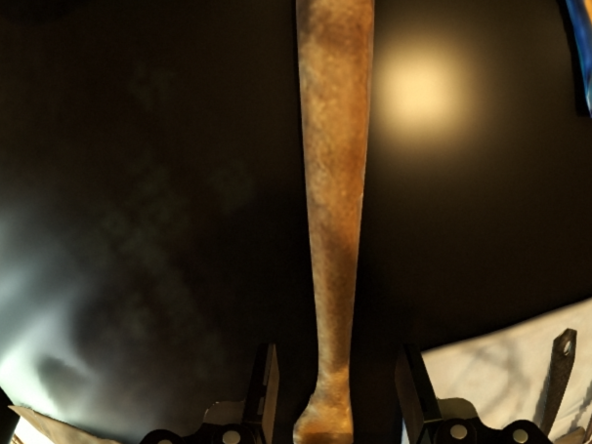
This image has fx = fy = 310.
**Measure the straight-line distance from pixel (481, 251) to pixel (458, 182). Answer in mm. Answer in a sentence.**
The distance separating pixel (481, 251) and pixel (458, 182) is roughly 35 mm.

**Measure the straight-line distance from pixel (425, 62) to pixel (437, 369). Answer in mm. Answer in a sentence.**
The distance separating pixel (425, 62) and pixel (437, 369) is roughly 142 mm.

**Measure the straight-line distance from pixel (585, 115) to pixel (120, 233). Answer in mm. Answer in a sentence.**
The distance separating pixel (585, 115) and pixel (120, 233) is roughly 225 mm.

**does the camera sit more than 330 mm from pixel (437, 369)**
No

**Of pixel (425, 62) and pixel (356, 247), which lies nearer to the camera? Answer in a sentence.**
Looking at pixel (425, 62) and pixel (356, 247), the camera sits closer to pixel (425, 62).

